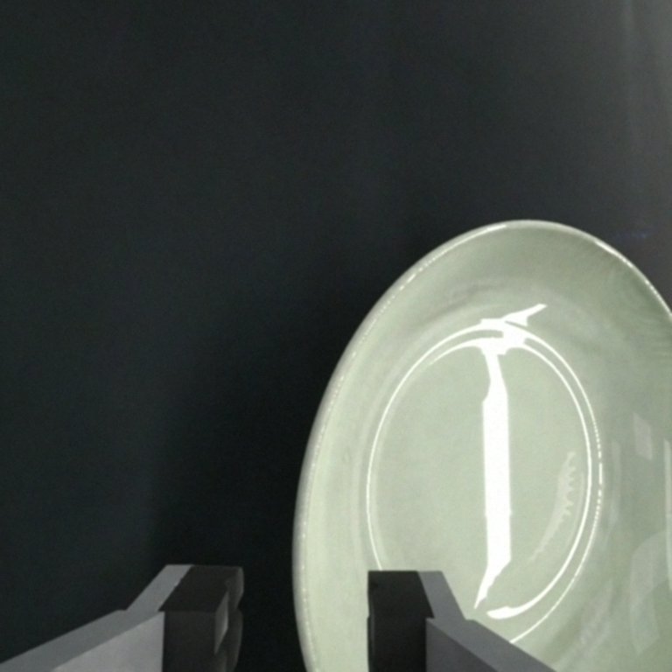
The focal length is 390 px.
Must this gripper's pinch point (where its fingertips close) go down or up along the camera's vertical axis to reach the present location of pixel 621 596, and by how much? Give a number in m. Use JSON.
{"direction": "down", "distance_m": 0.062}

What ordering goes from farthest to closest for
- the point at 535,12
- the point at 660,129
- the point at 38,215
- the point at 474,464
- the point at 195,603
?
the point at 660,129, the point at 535,12, the point at 474,464, the point at 38,215, the point at 195,603

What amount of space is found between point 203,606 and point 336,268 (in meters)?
0.105

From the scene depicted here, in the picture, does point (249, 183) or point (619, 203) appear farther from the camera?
point (619, 203)

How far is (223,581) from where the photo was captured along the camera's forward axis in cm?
7.0

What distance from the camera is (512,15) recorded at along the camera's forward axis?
185mm

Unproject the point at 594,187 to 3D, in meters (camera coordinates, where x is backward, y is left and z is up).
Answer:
(-0.202, -0.135, 0.077)

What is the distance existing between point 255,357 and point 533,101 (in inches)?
7.16

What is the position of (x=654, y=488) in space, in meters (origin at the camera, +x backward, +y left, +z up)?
(-0.184, -0.151, -0.072)

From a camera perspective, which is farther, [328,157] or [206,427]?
[328,157]

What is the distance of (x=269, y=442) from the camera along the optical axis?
12.6 cm

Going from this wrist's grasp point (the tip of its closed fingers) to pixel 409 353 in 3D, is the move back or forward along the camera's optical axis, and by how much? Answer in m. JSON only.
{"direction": "forward", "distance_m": 0.067}

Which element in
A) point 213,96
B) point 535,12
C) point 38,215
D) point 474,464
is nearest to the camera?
point 38,215

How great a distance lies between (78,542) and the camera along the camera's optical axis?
0.339 feet

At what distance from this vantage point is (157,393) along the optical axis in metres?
0.113

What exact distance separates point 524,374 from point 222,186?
0.473 ft

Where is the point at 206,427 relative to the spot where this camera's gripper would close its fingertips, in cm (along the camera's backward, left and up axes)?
(-3.9, 3.3, 2.6)

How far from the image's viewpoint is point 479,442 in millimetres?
158

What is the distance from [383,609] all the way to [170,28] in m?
0.164

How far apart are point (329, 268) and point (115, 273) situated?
0.067m

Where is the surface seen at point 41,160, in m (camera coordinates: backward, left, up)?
(-0.106, 0.080, 0.048)

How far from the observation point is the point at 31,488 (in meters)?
0.100

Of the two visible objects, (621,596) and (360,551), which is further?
(621,596)

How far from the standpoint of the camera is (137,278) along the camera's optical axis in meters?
0.113

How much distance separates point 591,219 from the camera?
200 millimetres

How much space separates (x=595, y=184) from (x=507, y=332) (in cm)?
10.5

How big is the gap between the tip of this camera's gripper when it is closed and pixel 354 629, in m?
0.060
